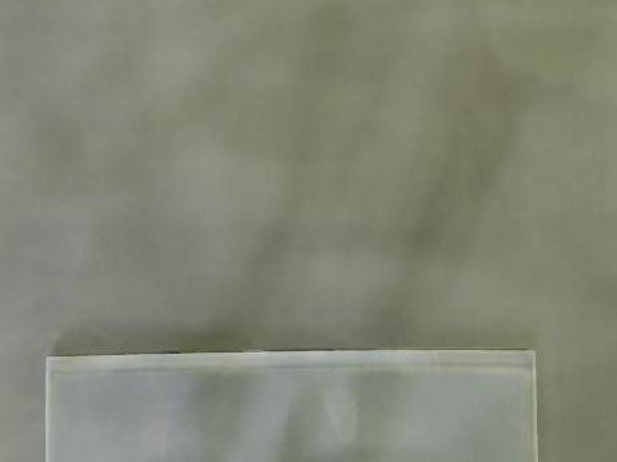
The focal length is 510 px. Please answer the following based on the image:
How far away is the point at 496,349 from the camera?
0.454ft

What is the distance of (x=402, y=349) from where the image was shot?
0.136 m

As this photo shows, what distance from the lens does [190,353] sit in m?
0.130

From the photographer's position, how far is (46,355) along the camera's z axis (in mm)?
126
